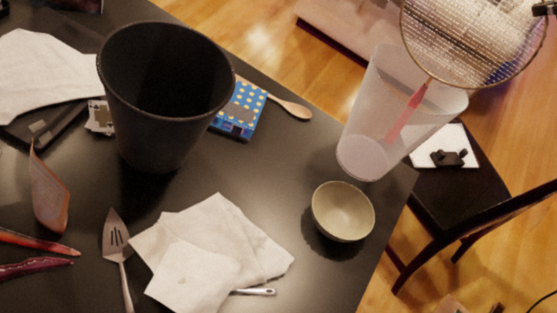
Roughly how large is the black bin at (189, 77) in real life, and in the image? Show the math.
Physical span: about 30.3 cm
Edge pixels: (151, 20), (188, 154)
Span in the image = sqrt((188 - 151)^2 + (154 - 20)^2) = 139 px
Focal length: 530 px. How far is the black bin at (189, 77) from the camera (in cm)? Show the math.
Distance from the camera = focal length * physical span / span in the image = 530 * 30.3 / 139 = 115.5 cm
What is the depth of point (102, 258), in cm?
108.9
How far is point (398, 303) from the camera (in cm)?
213.7
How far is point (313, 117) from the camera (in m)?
1.509
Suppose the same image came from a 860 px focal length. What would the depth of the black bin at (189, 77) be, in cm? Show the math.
Distance from the camera = focal length * physical span / span in the image = 860 * 30.3 / 139 = 187.5 cm
